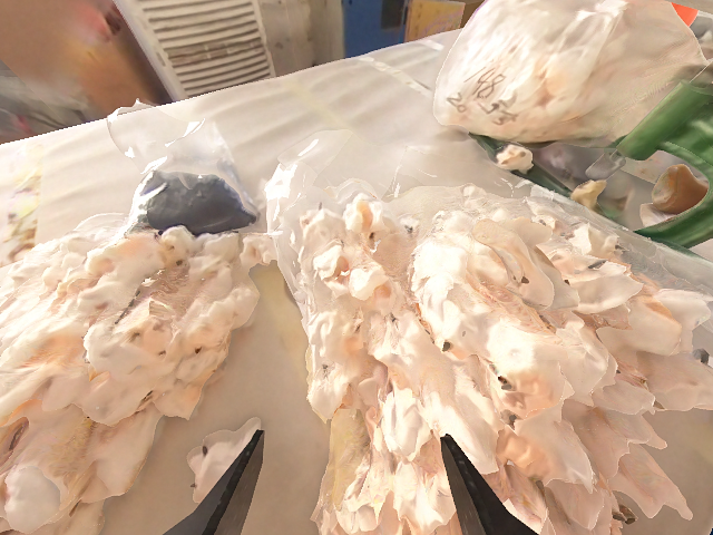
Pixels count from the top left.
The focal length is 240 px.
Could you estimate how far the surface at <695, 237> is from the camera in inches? 11.5 in
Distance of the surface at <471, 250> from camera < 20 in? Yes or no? Yes
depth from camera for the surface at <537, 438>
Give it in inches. 6.1 in
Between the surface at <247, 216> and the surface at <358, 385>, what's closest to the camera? The surface at <358, 385>
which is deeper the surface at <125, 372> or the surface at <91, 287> The surface at <91, 287>
